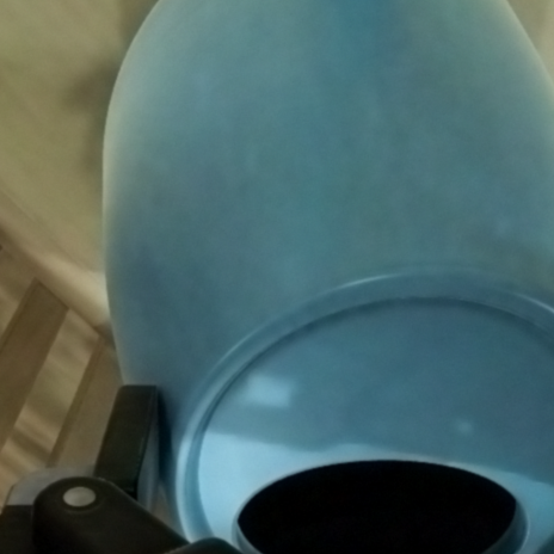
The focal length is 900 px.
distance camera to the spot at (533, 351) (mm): 141
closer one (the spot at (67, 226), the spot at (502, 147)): spot at (502, 147)
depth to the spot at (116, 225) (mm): 201
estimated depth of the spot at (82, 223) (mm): 343
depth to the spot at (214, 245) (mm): 152
